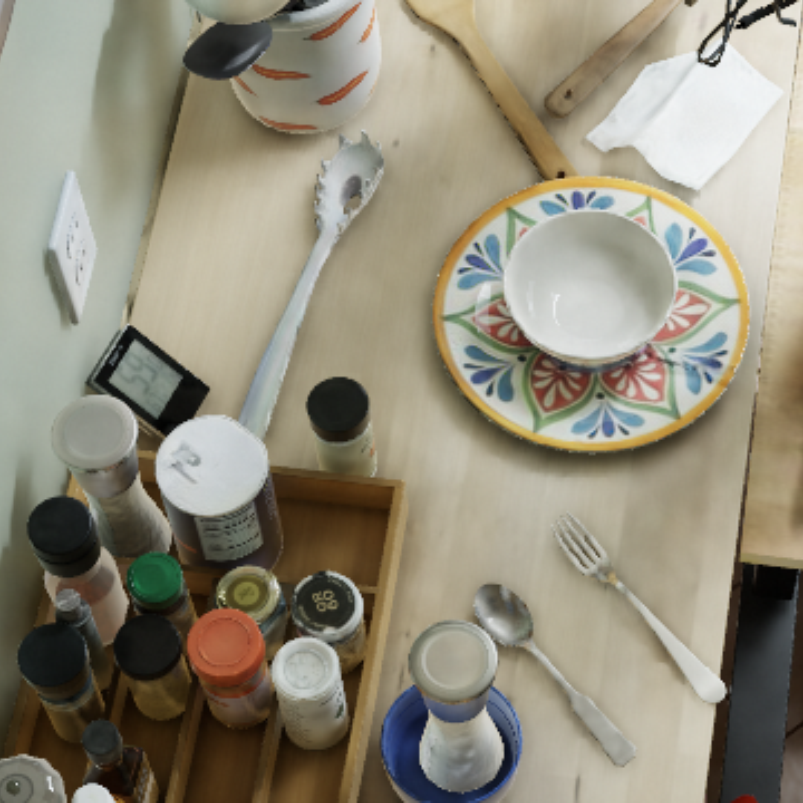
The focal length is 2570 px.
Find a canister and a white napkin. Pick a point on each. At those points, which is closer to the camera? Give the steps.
Canister: at (208, 498), depth ≈ 193.2 cm
White napkin: at (703, 128), depth ≈ 226.0 cm
Compare the depths: 193.2 < 226.0
Closer: canister
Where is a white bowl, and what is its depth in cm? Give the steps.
Location: (596, 282)
Edges: (501, 286), (678, 286)
Span in pixels = 678 − 501 = 177 px
Real span ≈ 14.6 cm
Depth = focal length × real span / span in pixels = 2570 × 14.6 / 177 = 212.0 cm
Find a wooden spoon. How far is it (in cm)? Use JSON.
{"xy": [565, 101], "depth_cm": 227.2}
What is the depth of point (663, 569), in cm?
207.3
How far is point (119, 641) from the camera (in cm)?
191.6
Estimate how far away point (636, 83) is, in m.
2.28
